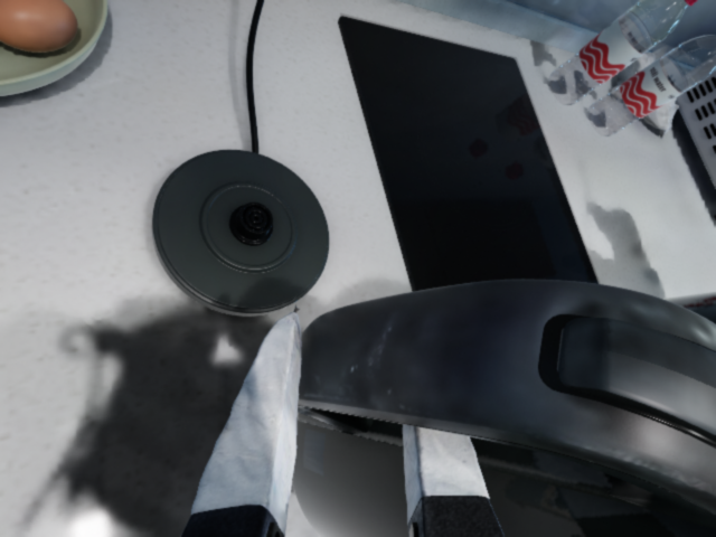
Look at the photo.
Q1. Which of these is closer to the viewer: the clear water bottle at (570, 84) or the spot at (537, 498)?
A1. the spot at (537, 498)

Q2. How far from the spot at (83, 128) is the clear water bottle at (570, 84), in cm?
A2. 65.4cm

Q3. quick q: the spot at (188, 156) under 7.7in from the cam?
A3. no

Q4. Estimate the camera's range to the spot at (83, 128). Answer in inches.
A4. 12.0in

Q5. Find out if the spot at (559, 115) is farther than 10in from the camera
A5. yes

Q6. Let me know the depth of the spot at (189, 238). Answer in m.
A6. 0.300m

